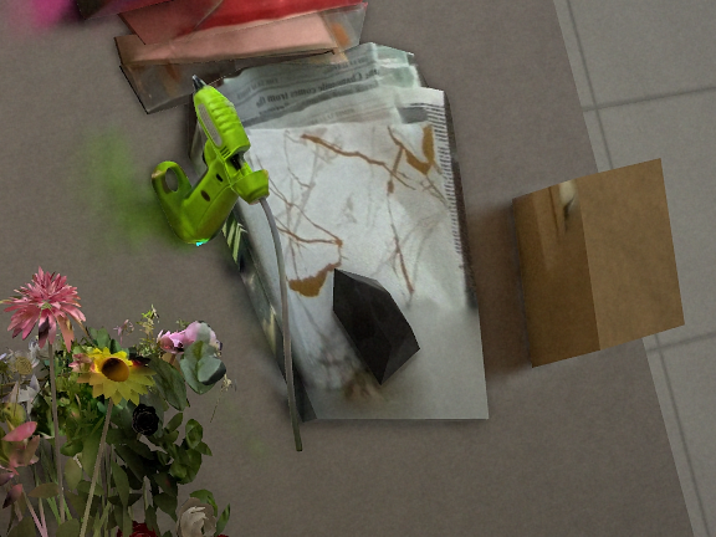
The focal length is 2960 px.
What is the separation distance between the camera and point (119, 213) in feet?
10.547

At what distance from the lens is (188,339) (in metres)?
3.096

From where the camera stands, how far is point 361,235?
3430 millimetres

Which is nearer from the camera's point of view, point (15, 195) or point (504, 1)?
point (15, 195)

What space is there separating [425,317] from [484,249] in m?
0.157

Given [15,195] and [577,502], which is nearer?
[15,195]

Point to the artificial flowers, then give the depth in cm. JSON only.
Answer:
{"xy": [95, 379], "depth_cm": 293.9}

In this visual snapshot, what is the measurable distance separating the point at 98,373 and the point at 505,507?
2.401 ft

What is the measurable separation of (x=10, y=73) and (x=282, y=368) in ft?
1.503

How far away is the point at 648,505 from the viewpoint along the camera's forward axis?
3.675 m

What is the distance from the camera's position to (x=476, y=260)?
3.562 meters

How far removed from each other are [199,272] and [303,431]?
21.9cm

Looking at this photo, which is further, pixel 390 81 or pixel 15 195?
pixel 390 81

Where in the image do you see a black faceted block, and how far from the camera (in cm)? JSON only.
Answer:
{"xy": [366, 321], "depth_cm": 335.4}

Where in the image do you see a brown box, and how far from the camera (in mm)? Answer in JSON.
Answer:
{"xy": [566, 267], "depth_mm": 3548}

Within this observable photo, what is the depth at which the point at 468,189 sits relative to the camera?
3.576 m

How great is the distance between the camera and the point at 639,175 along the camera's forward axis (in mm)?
3614

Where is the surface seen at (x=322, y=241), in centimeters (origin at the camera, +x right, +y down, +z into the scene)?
(-4.0, -3.1, 338.2)

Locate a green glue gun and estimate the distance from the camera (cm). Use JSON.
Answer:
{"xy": [201, 206], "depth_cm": 323.2}

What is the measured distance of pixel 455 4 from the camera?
142.80 inches

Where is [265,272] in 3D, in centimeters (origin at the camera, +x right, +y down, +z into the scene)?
(-10.3, 0.5, 329.7)
